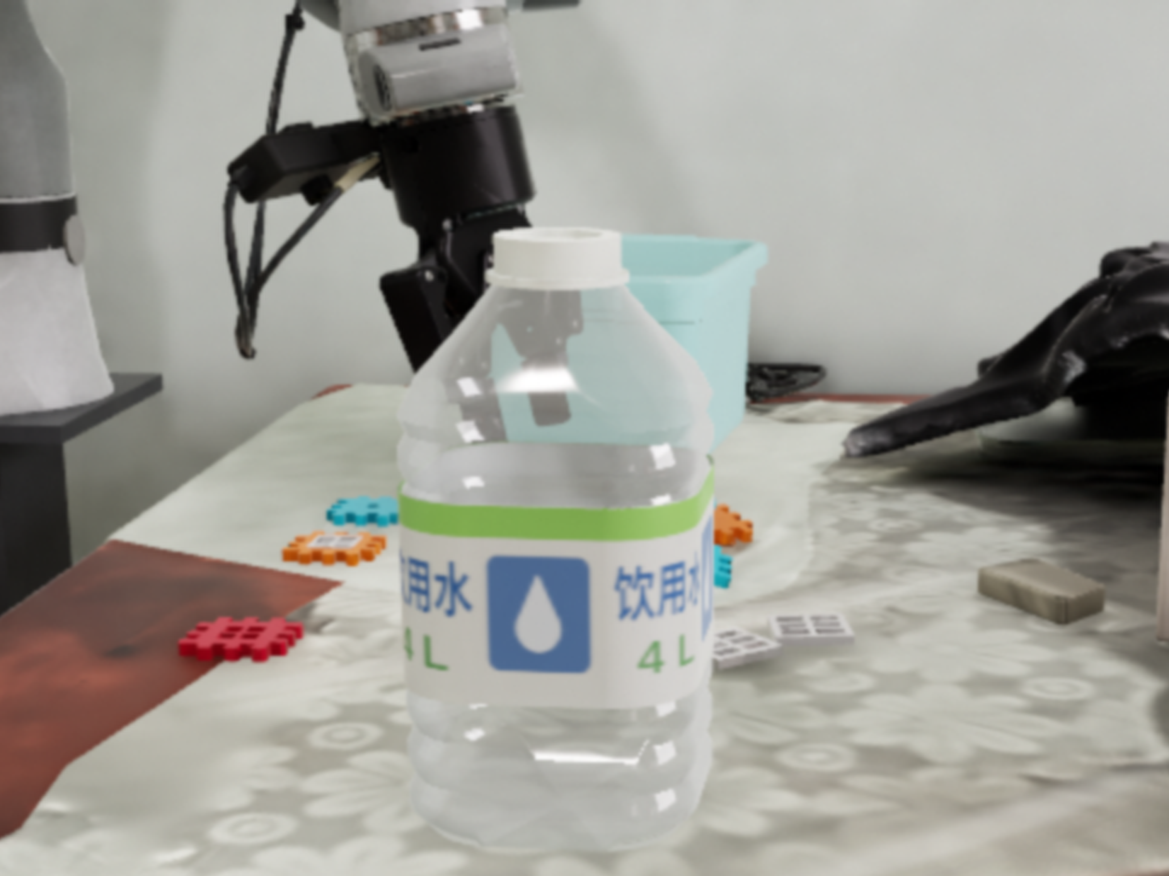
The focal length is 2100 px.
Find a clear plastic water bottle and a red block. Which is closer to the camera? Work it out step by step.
Clear plastic water bottle: at (533, 543), depth ≈ 70.4 cm
Red block: at (277, 635), depth ≈ 96.1 cm
Depths: 70.4 < 96.1
Closer: clear plastic water bottle
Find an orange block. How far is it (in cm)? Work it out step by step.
Pixel: (330, 548)
Edge pixels: (283, 548), (384, 548)
Span in the image = 384 − 283 = 101 px
Real span ≈ 5.2 cm
Distance from the camera = focal length × real span / span in the image = 2100 × 5.2 / 101 = 108.1 cm
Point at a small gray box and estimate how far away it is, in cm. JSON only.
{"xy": [1034, 594], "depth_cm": 102.5}
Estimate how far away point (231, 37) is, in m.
1.57
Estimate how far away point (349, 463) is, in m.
1.34
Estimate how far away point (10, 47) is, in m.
1.35
